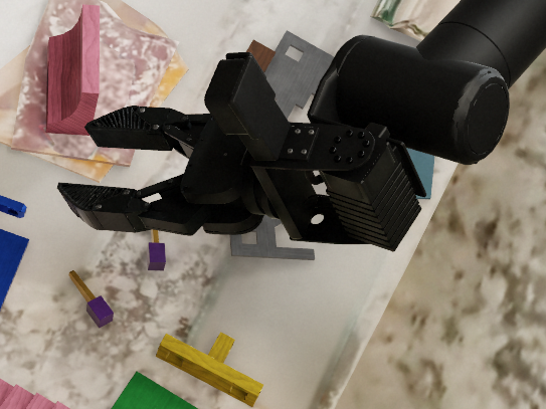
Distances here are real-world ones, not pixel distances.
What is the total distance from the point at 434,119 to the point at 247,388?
31.4 cm

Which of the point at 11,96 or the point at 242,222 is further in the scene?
the point at 11,96

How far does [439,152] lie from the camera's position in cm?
141.9

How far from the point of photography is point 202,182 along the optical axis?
56.39 inches

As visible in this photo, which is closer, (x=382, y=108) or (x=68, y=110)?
(x=382, y=108)

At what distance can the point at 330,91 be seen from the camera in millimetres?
1449

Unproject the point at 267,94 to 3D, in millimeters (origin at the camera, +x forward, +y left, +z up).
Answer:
(1373, 4, 78)

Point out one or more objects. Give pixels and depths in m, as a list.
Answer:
- beige orange slab (1, 95): 1.697 m
- yellow wooden bar (177, 357): 1.609 m
- pink curved block (76, 48): 1.679 m
- wedge (97, 308): 1.605 m

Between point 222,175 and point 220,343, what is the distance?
222mm

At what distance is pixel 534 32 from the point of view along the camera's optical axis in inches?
57.97

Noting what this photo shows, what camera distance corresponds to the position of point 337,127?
4.565 feet

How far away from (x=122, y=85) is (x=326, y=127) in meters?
0.373

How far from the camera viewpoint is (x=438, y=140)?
140.8 cm

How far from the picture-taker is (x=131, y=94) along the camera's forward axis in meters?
1.719

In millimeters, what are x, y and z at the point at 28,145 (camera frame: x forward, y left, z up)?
(1675, 213, 52)

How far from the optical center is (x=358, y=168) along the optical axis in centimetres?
137.2

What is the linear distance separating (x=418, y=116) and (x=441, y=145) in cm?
2.7

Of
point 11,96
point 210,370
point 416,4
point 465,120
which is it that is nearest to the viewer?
point 465,120
